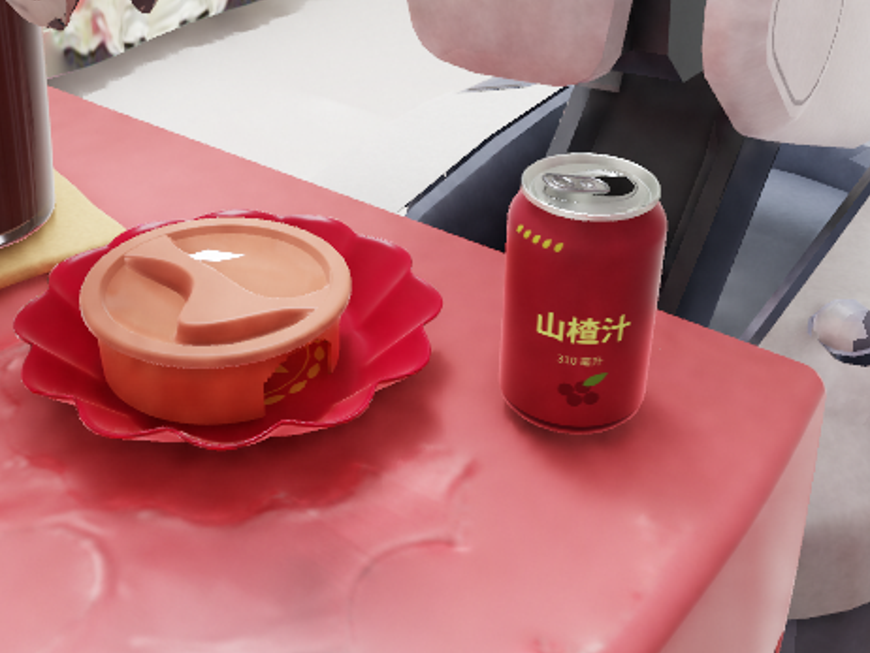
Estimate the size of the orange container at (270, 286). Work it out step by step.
Real span ≈ 11.2 cm
Edges: (85, 321), (338, 321)
Span in the image = 338 − 85 = 253 px
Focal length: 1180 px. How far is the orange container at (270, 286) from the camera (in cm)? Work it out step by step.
Distance from the camera = focal length × real span / span in the image = 1180 × 11.2 / 253 = 52.2 cm
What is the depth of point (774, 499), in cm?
52.0
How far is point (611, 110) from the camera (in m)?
1.061
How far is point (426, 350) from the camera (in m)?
0.531
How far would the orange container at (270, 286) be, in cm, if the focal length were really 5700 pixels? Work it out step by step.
Distance from the camera = focal length × real span / span in the image = 5700 × 11.2 / 253 = 252.3 cm
